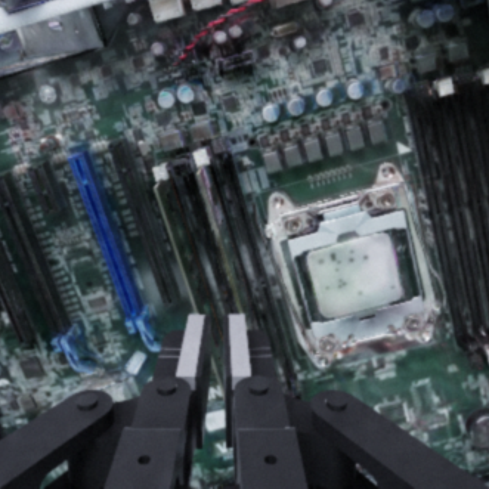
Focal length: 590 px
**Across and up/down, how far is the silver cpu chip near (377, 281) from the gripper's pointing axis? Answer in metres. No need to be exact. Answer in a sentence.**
To line the gripper up with the silver cpu chip near (377, 281) in its own frame, it should move 0.08m to the right and 0.03m down.

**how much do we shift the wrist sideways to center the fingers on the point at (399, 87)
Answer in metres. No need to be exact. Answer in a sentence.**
Laterally, the point at (399, 87) lies away from the gripper tips by 0.08m to the right.

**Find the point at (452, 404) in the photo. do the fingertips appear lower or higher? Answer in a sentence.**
The fingertips are higher in the photo.

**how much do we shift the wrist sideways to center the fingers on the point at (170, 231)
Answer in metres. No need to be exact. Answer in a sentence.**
Laterally, the point at (170, 231) lies away from the gripper tips by 0.02m to the left.

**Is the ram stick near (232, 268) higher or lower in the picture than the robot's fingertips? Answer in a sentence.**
The ram stick near (232, 268) is higher in the picture.

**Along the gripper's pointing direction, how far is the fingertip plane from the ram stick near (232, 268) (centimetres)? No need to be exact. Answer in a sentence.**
Along the tool axis, the ram stick near (232, 268) sits beyond the tool tip by 10cm.

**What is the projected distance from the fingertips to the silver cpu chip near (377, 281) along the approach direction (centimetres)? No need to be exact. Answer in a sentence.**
The gripper's remaining advance to be level with the silver cpu chip near (377, 281) is 11cm.

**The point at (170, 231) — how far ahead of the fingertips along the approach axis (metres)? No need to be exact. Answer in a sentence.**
The approach depth from the fingertips to the point at (170, 231) is about 0.09m.

